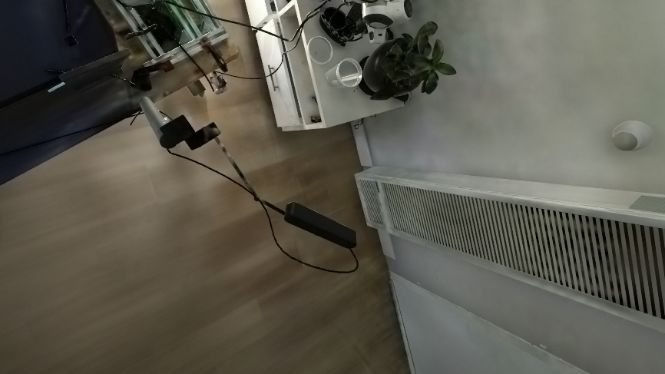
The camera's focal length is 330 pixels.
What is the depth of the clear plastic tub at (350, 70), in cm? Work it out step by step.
Actual size ≈ 15.6 cm
Edges: (326, 72), (362, 72)
Size in the image = 362 - 326 = 36 px
Depth = focal length · actual size / size in the image = 330 · 15.6 / 36 = 143.0 cm
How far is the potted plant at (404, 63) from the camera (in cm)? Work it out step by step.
Actual size ≈ 21.9 cm
Edges: (393, 39), (416, 88)
Size in the image = √((416 - 393)² + (88 - 39)²) = 54 px
Depth = focal length · actual size / size in the image = 330 · 21.9 / 54 = 133.8 cm
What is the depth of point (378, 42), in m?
1.29
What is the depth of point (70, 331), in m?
1.48
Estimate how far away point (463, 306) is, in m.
1.83
